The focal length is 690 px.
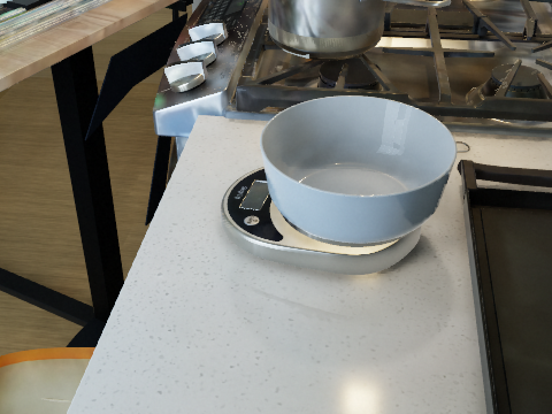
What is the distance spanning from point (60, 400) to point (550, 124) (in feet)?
3.06

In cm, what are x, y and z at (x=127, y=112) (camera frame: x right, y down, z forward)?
(-60.4, -38.5, 279.0)

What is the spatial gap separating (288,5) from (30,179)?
1.75 m

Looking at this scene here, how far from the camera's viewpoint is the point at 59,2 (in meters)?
1.18

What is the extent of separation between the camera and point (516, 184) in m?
0.76

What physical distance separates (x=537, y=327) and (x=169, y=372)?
30.1 centimetres

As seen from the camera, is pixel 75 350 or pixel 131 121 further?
pixel 131 121

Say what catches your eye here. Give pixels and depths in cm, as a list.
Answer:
- range knob [192, 83]: 90.1 cm
- gray bowl [373, 182]: 68.6 cm

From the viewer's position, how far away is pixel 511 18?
49.14 inches

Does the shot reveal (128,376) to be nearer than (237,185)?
Yes

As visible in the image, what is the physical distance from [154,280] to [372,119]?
0.27 m

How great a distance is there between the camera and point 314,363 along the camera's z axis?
0.55 metres

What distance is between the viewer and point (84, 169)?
1392 millimetres

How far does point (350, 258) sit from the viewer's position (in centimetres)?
62.2

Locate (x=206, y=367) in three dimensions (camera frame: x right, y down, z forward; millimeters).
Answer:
(-56, 128, 552)

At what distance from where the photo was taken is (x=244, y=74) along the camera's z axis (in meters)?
0.90

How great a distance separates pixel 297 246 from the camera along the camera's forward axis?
0.64 m
